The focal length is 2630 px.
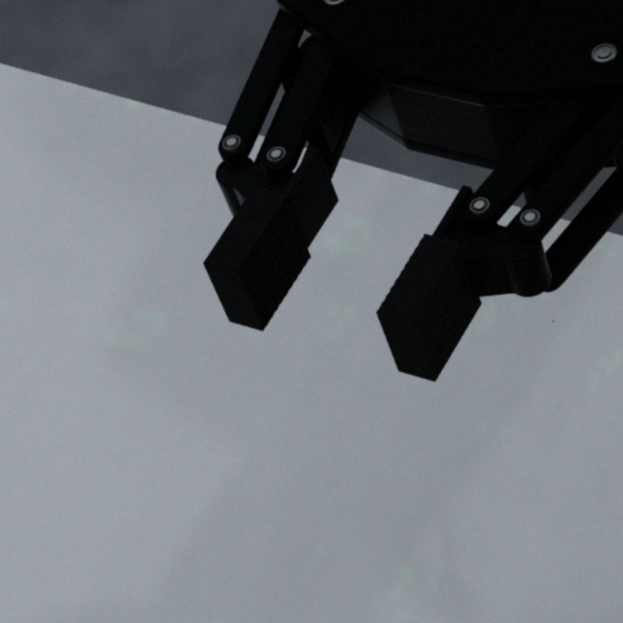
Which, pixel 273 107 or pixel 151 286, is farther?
pixel 273 107

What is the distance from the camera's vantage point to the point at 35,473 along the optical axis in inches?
27.20

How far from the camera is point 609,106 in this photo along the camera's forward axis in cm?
51.6

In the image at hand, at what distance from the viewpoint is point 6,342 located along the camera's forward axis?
2.343ft

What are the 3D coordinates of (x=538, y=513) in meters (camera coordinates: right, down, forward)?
(0.059, 0.052, 0.683)

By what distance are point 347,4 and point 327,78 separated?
1.7 centimetres

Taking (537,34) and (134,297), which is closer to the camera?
(537,34)

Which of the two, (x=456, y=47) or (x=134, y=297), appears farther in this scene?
(x=134, y=297)

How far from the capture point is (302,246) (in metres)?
0.51

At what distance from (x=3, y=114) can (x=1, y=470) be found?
0.12m

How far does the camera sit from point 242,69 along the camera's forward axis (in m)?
1.73

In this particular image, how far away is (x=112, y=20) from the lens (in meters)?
1.76

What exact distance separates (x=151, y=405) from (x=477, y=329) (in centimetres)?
9.1

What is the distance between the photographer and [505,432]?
697 mm

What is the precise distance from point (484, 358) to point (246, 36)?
41.79 inches

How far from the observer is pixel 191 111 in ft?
5.62

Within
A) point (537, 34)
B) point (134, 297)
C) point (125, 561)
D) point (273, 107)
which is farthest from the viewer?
point (273, 107)

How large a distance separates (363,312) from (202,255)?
0.05 meters

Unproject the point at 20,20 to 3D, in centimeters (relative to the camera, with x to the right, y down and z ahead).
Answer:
(-19.4, -19.4, 175.9)

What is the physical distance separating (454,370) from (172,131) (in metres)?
0.11

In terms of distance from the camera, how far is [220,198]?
0.74m

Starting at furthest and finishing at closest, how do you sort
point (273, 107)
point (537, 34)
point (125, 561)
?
point (273, 107) → point (125, 561) → point (537, 34)

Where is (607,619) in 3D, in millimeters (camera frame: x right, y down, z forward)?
(75, 78, 666)
